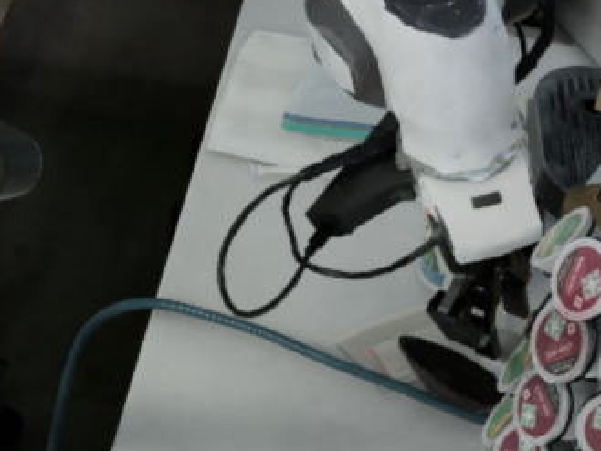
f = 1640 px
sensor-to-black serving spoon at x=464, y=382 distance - 4 ft
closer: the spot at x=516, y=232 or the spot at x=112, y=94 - the spot at x=516, y=232
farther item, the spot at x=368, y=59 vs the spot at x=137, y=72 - the spot at x=137, y=72
